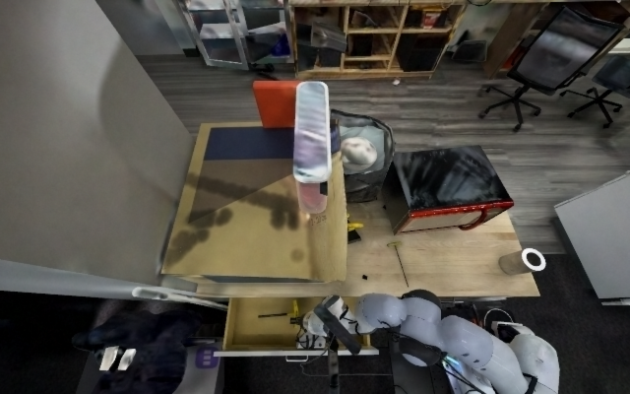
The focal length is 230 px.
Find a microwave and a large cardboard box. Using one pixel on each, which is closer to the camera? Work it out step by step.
Microwave: pixel (438, 178), depth: about 111.1 cm
Large cardboard box: pixel (248, 220), depth: about 96.8 cm
Compare the depths: 96.8 < 111.1
Closer: large cardboard box
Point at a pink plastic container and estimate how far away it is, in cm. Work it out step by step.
Pixel: (313, 195)
Opposite edges: (297, 196), (327, 196)
Size in pixels = 327 - 297 = 30 px
Physical size: about 11.0 cm
Depth = focal length * physical size / size in pixels = 230 * 11.0 / 30 = 84.3 cm
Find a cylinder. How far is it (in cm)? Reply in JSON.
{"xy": [534, 263], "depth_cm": 110.2}
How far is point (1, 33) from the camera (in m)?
0.456
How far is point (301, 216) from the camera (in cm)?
97.2
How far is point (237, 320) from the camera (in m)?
1.242
